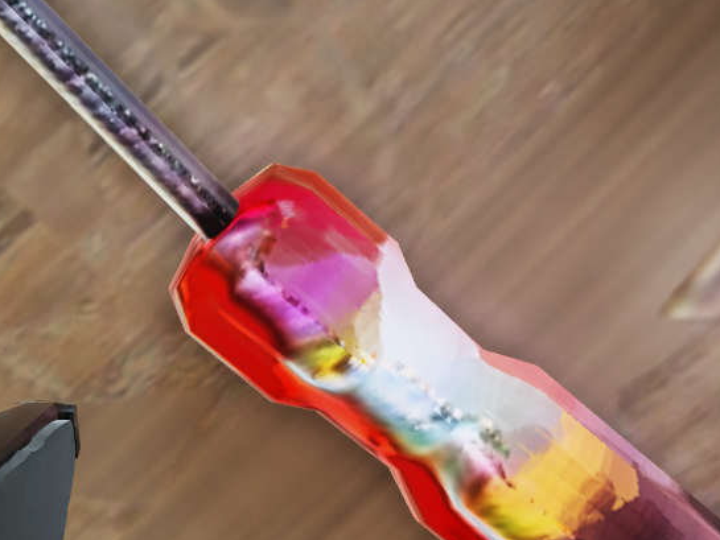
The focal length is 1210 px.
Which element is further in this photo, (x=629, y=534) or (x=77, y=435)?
(x=629, y=534)

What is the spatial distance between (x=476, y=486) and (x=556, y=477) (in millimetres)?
11

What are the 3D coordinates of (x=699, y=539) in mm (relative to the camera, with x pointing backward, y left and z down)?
(-156, -43, 34)

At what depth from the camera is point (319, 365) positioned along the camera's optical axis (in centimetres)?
14.0

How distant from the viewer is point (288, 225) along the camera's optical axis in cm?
13.8

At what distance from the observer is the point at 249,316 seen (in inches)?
5.45

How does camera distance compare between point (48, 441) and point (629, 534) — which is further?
point (629, 534)

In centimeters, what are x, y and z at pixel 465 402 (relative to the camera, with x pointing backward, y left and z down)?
(-14.7, -1.3, 1.6)

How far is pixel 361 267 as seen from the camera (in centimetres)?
14.1

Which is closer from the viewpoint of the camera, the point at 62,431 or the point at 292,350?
the point at 62,431

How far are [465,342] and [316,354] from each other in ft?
0.070

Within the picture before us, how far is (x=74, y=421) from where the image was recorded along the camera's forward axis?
0.366ft

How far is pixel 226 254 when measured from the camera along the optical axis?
0.451 feet

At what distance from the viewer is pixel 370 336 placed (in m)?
0.142

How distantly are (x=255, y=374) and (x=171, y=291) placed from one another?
0.014 meters

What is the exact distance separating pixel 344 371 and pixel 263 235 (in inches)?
0.74

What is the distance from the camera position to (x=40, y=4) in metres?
0.131
